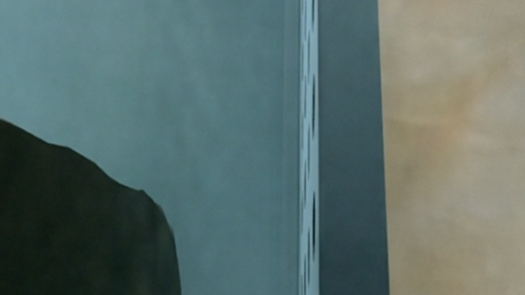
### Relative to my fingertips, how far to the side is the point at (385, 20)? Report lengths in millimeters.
right by 28 mm

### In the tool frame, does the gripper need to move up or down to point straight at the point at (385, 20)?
down

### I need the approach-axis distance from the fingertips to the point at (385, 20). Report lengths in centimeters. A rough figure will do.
around 22 cm

